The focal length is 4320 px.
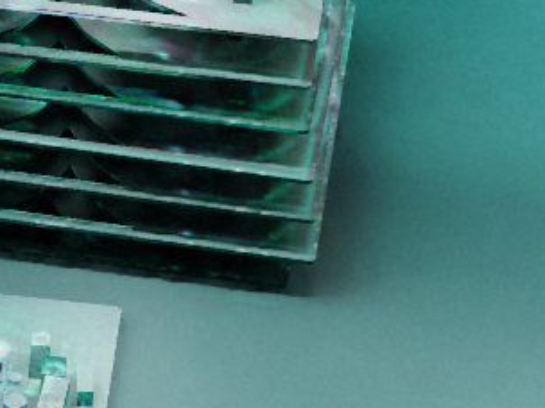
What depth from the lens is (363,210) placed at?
4.957 feet

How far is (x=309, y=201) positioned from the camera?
1452mm

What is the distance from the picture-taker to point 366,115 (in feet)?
5.101

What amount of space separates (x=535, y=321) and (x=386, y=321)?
5.1cm

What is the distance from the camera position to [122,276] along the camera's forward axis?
147.1 centimetres

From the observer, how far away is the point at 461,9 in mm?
1611

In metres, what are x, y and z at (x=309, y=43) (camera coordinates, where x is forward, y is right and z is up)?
(1.397, 0.012, 0.052)

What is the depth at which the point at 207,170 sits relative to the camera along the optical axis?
1460 mm

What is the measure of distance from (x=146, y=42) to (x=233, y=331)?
105 millimetres

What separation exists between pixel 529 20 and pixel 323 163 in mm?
170

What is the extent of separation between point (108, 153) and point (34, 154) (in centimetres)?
3.6

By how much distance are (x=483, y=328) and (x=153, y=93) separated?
0.140 m

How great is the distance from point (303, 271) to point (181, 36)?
0.342 ft

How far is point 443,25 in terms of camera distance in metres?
1.602

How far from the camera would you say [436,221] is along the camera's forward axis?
4.952 ft

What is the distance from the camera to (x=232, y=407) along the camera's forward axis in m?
1.422

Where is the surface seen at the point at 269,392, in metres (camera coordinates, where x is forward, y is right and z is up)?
(1.429, -0.001, -0.063)

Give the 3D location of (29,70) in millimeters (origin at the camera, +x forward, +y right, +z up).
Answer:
(1467, -82, 45)
